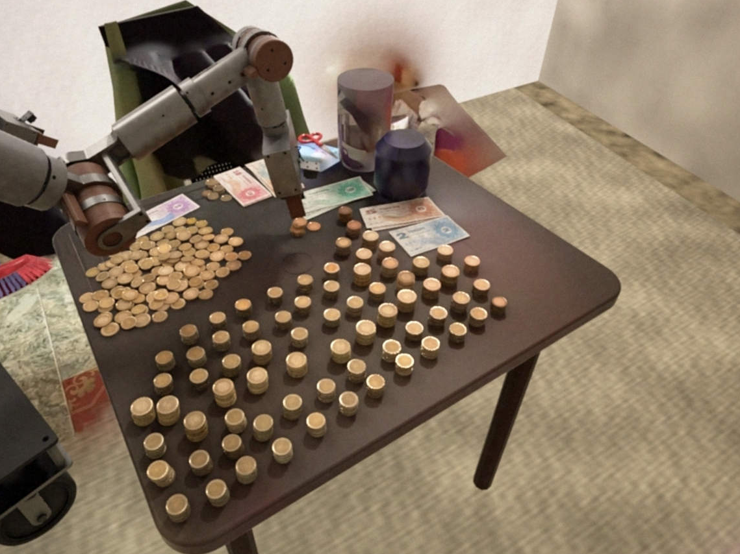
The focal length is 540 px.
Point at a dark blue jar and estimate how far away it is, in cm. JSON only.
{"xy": [400, 146], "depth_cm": 102.1}
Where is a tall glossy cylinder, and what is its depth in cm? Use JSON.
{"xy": [366, 122], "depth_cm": 109.5}
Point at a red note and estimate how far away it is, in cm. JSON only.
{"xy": [231, 181], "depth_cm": 115.0}
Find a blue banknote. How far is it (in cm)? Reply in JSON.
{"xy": [409, 238], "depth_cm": 99.9}
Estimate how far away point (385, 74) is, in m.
1.109
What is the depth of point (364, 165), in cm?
116.3
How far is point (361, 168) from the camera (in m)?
1.168
